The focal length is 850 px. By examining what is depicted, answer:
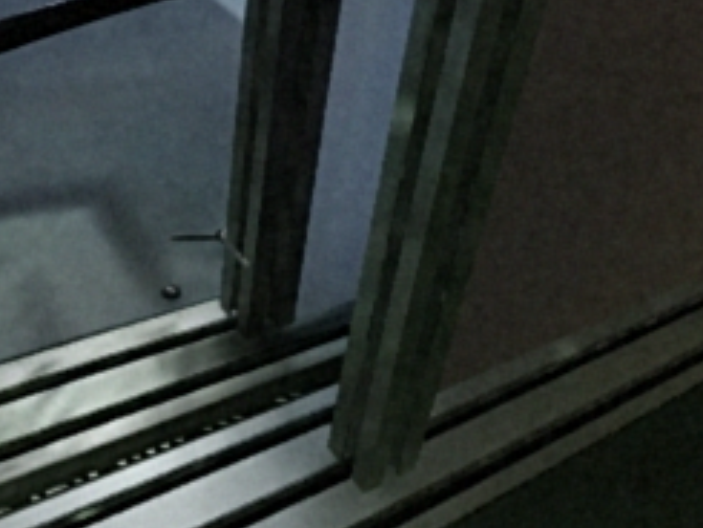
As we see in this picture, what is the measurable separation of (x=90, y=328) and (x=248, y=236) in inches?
3.63

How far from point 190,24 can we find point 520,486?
51.2 centimetres

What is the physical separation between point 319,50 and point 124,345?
0.176 meters

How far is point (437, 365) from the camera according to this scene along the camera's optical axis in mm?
349

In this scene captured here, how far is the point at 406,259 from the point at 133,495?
0.159 m

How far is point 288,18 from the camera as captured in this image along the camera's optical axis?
1.102 feet

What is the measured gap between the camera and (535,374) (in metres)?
0.460

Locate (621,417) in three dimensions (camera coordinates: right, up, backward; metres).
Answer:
(0.136, -0.076, -0.435)

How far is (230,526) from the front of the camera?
36.2 cm

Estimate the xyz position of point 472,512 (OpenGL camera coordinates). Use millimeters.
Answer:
(52, -105, -377)

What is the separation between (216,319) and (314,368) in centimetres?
5.8

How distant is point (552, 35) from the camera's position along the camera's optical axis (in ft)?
1.043

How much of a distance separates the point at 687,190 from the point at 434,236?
231 mm

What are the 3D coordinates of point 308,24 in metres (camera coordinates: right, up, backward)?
(-0.018, 0.102, -0.353)

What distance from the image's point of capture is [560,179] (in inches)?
14.98

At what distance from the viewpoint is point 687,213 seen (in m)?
0.480

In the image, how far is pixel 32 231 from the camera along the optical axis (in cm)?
47.8

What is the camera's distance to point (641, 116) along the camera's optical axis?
0.390m
